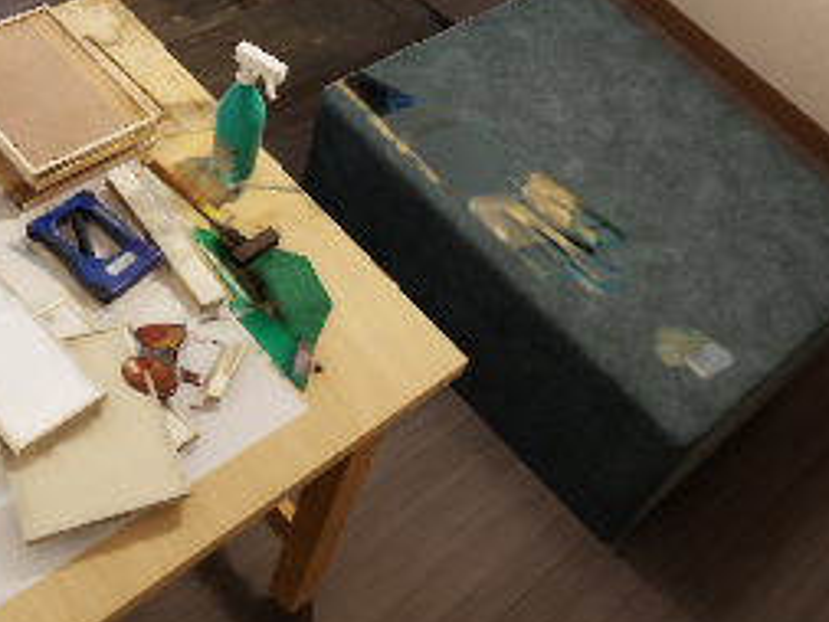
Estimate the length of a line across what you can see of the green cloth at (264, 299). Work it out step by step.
True size ≈ 15.6 cm
Endpoints: (234, 317), (316, 271)
Apparent size = √((316 - 234)² + (317 - 271)²) = 94 px
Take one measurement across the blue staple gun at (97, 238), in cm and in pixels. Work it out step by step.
True size ≈ 11.8 cm
Endpoints: (65, 271), (117, 219)
Apparent size = √((117 - 65)² + (271 - 219)²) = 74 px
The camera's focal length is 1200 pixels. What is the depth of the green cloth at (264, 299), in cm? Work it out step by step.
Depth = focal length · true size / apparent size = 1200 · 15.6 / 94 = 199.1 cm
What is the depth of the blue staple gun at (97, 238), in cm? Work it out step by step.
Depth = focal length · true size / apparent size = 1200 · 11.8 / 74 = 191.4 cm
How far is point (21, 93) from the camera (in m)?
1.936
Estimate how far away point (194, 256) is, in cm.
188.0
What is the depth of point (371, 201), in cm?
290.7
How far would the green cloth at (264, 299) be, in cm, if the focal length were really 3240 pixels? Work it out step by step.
Depth = focal length · true size / apparent size = 3240 · 15.6 / 94 = 537.7 cm
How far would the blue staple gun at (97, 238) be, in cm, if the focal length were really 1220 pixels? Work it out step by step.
Depth = focal length · true size / apparent size = 1220 · 11.8 / 74 = 194.5 cm
